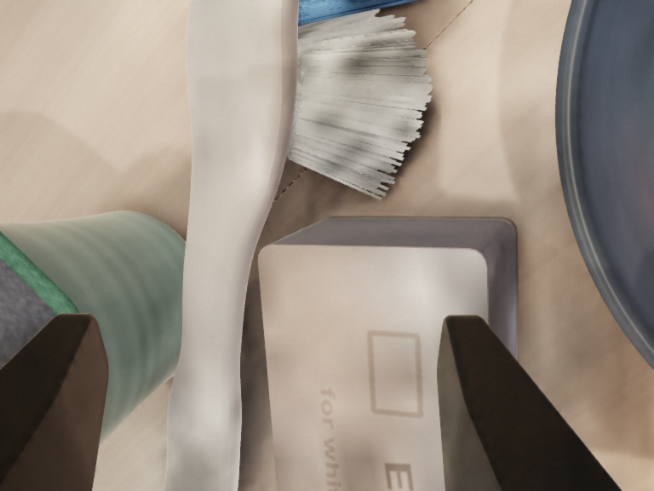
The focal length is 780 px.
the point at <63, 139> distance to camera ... 26.5 cm
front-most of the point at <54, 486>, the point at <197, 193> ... the point at <54, 486>
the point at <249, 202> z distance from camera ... 20.0 cm
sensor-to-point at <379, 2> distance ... 18.5 cm
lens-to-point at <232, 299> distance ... 21.0 cm
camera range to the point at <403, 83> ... 19.5 cm
